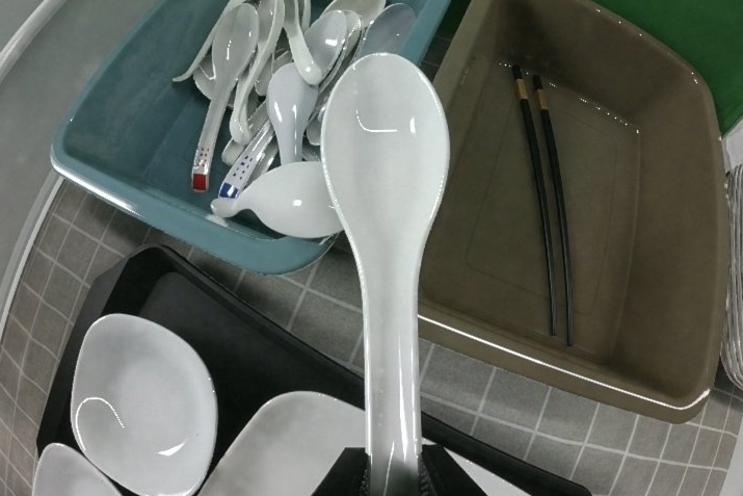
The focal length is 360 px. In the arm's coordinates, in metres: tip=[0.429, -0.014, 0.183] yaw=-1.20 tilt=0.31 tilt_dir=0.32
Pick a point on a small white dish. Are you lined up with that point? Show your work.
Small white dish: at (143, 423)
Spot straight below the gripper: (380, 402)
Offset right in the picture ≈ -0.174 m
Offset up in the picture ≈ -0.035 m
Picture right, in the arm's axes = (cos(yaw), sin(yaw)) = (cos(-1.20), sin(-1.20)) = (0.362, -0.932)
Picture up, in the arm's axes = (-sin(yaw), cos(yaw)) = (0.932, 0.362)
Move = offset right · picture right + offset up · picture up = -0.174 · (0.362, -0.932) + (-0.035) · (0.932, 0.362) = (-0.096, 0.149) m
Goal = tip + move = (0.429, -0.014) + (-0.096, 0.149) = (0.333, 0.135) m
Distance to move = √((-0.096)² + 0.149²) = 0.177 m
Lined up (within 0.02 m)? 0.177 ≥ 0.02, so no
